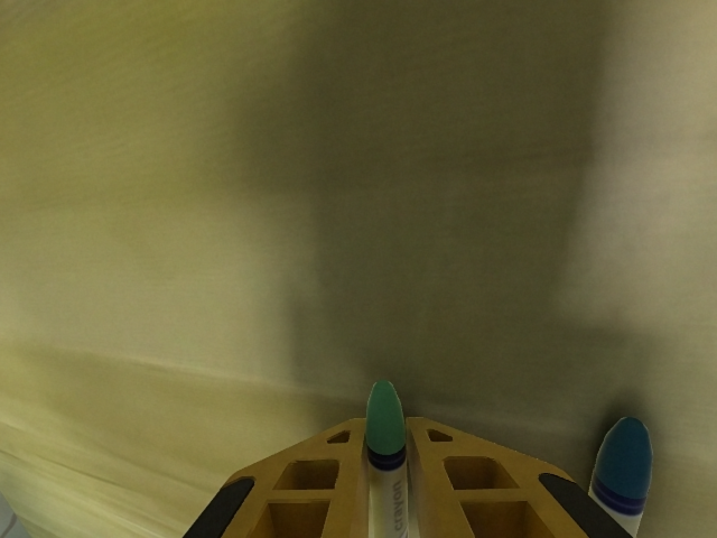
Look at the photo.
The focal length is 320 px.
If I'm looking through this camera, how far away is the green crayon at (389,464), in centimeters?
7.9 centimeters.
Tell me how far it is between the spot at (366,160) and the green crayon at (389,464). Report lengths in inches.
2.9 inches.
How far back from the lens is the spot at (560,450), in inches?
3.4 inches.
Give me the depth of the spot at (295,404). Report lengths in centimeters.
11.7 centimeters.
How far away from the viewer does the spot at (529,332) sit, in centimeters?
7.8 centimeters.
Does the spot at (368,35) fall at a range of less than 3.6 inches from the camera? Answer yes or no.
Yes.
